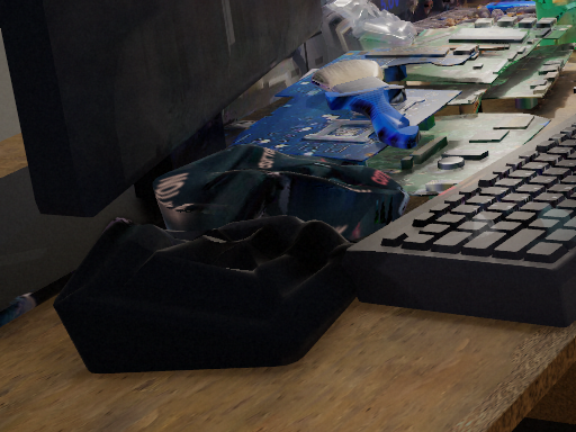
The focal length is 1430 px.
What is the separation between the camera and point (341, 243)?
881 mm

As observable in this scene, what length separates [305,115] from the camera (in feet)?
3.739

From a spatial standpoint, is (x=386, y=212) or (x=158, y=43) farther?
(x=386, y=212)

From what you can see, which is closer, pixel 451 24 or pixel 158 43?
pixel 158 43

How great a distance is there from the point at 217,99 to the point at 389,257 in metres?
0.225

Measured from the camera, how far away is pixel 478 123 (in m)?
1.146

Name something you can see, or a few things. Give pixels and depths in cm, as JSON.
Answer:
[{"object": "blue handled paint brush", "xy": [366, 78], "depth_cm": 115.3}]

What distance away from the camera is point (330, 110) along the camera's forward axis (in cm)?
114.1

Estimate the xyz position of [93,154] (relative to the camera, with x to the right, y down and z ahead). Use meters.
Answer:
(-0.109, -0.034, 0.803)

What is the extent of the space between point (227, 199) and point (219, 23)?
0.484 feet

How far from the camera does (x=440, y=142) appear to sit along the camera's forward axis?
1.086 m

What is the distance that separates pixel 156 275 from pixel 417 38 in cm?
61.9

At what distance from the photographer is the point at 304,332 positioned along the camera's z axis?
0.779 m

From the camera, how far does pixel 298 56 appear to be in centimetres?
138.0

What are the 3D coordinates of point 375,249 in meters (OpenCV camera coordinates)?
(0.051, 0.019, 0.833)

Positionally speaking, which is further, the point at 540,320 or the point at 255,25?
the point at 255,25

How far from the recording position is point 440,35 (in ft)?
4.470

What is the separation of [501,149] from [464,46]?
7.82 inches
